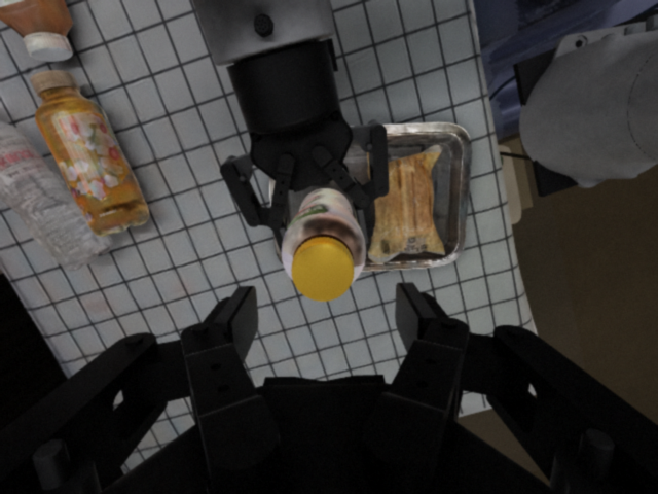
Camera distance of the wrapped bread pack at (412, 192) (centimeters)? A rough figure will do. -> 41 cm.
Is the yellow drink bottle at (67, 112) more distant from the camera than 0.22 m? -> Yes.
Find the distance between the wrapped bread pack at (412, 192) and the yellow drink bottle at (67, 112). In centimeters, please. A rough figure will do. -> 40 cm.
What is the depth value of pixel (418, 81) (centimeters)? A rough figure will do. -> 41 cm.
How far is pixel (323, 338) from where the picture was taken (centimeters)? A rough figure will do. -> 50 cm.
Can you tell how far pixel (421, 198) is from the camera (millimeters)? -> 413 mm.
